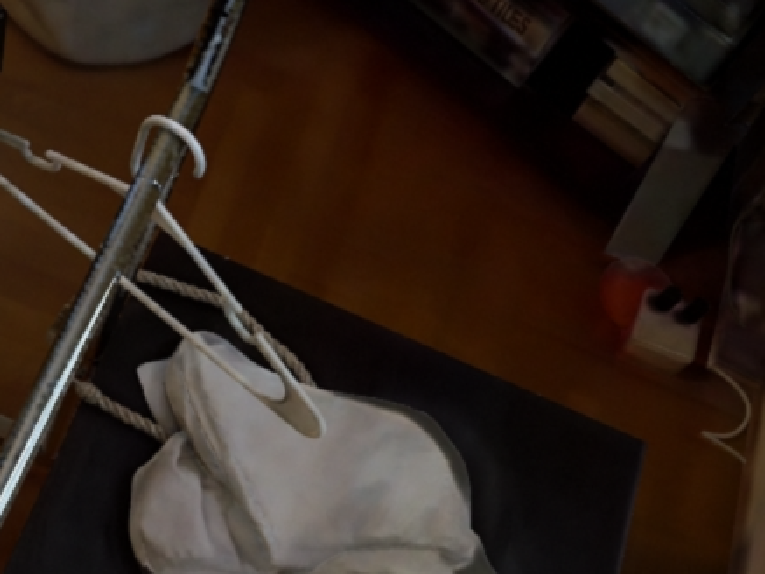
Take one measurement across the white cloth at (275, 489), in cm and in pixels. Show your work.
True size: about 30.8 cm
Endpoints: (145, 464), (470, 528)
Apparent size = sqrt((470 - 145)^2 + (528 - 464)^2) = 331 px
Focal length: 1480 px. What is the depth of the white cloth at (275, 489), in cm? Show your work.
Distance from the camera = focal length * true size / apparent size = 1480 * 30.8 / 331 = 137.7 cm
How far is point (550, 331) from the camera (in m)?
2.14
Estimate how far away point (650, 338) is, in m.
2.11
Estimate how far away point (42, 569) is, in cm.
129.1
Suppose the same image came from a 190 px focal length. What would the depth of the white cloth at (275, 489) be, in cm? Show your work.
Distance from the camera = focal length * true size / apparent size = 190 * 30.8 / 331 = 17.7 cm
